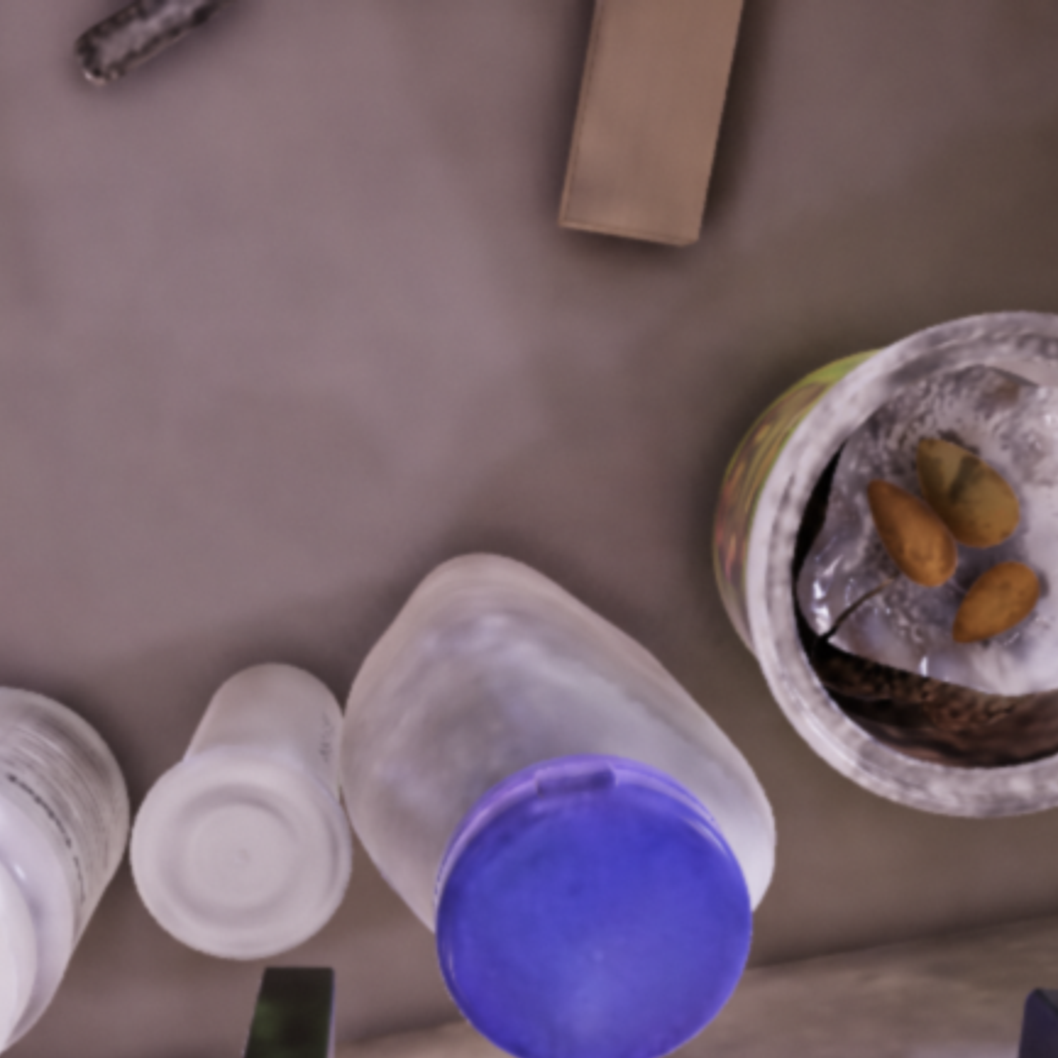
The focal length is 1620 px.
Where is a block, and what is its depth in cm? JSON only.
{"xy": [634, 169], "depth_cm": 30.0}
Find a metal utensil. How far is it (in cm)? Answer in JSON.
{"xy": [174, 20], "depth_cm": 30.3}
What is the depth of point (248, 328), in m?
0.32
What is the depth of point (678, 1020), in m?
0.21
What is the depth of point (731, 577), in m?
0.31
